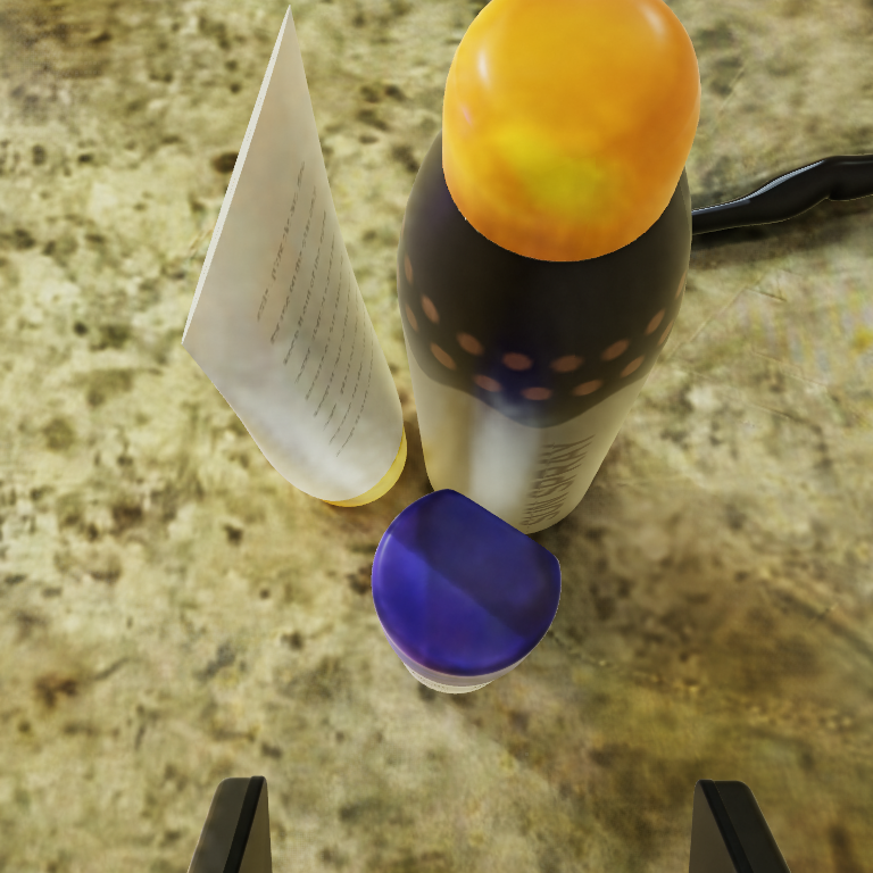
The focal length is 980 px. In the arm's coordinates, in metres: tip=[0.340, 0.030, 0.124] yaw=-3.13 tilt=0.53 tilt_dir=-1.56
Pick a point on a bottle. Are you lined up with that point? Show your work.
Bottle: at (547, 379)
Where the gripper would land: (460, 767)
Error right in the image ≈ 0.012 m
Error up in the image ≈ 0.068 m
Image right, in the arm's axes = (cos(yaw), sin(yaw)) = (cos(-3.13), sin(-3.13)) = (-1.000, -0.012)
Image up, in the arm's axes = (-sin(yaw), cos(yaw)) = (0.012, -1.000)
Move = error right × image right + error up × image up = 0.012 × (-1.000, -0.012) + 0.068 × (0.012, -1.000) = (-0.011, -0.068) m
Goal = tip + move = (0.340, 0.030) + (-0.011, -0.068) = (0.329, -0.038) m
Length of the move = √((-0.011)² + (-0.068)²) = 0.069 m
Lined up (within 0.02 m)? 0.069 ≥ 0.02, so no
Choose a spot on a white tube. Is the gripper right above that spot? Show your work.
White tube: at (254, 288)
Where the gripper would land: (460, 767)
Error right in the image ≈ -0.036 m
Error up in the image ≈ 0.082 m
Image right, in the arm's axes = (cos(yaw), sin(yaw)) = (cos(-3.13), sin(-3.13)) = (-1.000, -0.012)
Image up, in the arm's axes = (-sin(yaw), cos(yaw)) = (0.012, -1.000)
Move = error right × image right + error up × image up = -0.036 × (-1.000, -0.012) + 0.082 × (0.012, -1.000) = (0.037, -0.082) m
Goal = tip + move = (0.340, 0.030) + (0.037, -0.082) = (0.377, -0.052) m
Length of the move = √(0.037² + (-0.082)²) = 0.090 m
Lined up (within 0.02 m)? 0.090 ≥ 0.02, so no
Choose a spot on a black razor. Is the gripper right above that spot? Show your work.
Black razor: at (797, 191)
Where the gripper would land: (460, 767)
Error right in the image ≈ 0.109 m
Error up in the image ≈ 0.176 m
Image right, in the arm's axes = (cos(yaw), sin(yaw)) = (cos(-3.13), sin(-3.13)) = (-1.000, -0.012)
Image up, in the arm's axes = (-sin(yaw), cos(yaw)) = (0.012, -1.000)
Move = error right × image right + error up × image up = 0.109 × (-1.000, -0.012) + 0.176 × (0.012, -1.000) = (-0.107, -0.177) m
Goal = tip + move = (0.340, 0.030) + (-0.107, -0.177) = (0.233, -0.147) m
Length of the move = √((-0.107)² + (-0.177)²) = 0.207 m
Lined up (within 0.02 m)? 0.207 ≥ 0.02, so no
